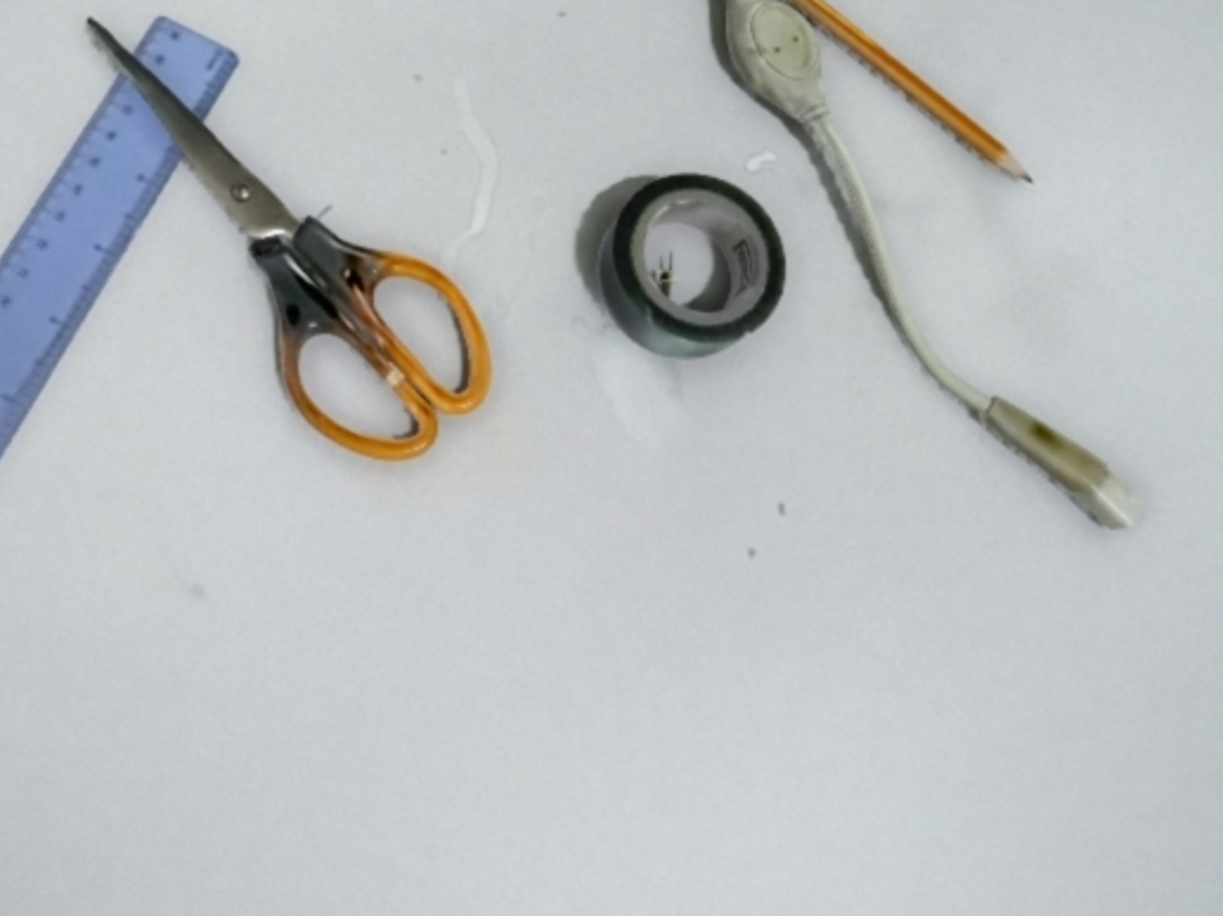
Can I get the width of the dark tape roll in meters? 0.061 m.
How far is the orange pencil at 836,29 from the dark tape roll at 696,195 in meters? 0.100 m.
